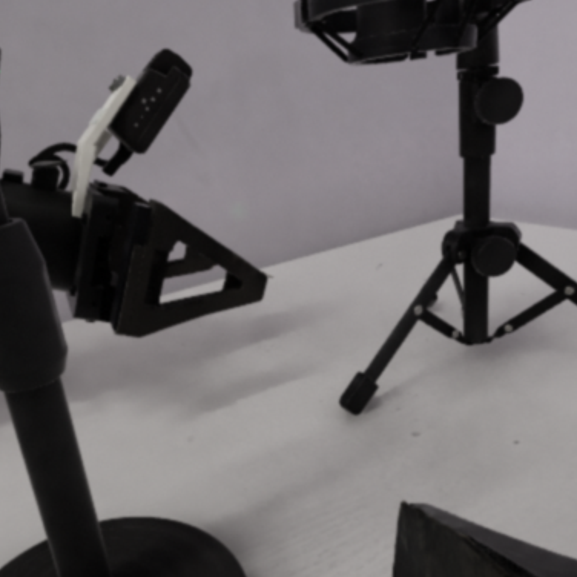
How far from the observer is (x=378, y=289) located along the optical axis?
551mm

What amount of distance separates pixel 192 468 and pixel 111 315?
90 millimetres

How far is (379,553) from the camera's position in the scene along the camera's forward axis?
0.243m

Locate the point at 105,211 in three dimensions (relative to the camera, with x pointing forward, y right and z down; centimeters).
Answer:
(31.1, -9.3, -3.8)

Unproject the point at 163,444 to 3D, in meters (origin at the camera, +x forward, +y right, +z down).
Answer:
(0.335, -0.070, 0.086)

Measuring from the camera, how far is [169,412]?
14.58 inches

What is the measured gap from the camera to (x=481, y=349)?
0.416 metres

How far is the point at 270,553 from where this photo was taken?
0.247 metres

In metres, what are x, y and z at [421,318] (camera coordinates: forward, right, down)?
(0.369, 0.074, 0.018)

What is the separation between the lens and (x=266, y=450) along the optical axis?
321 millimetres

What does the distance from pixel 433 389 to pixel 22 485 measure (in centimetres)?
23.4

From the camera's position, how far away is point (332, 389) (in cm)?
38.1

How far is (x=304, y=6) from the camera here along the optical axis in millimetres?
262

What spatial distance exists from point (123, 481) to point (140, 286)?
0.099m

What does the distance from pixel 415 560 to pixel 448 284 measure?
1.540ft

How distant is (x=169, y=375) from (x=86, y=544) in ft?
0.780

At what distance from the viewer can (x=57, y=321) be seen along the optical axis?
0.560ft
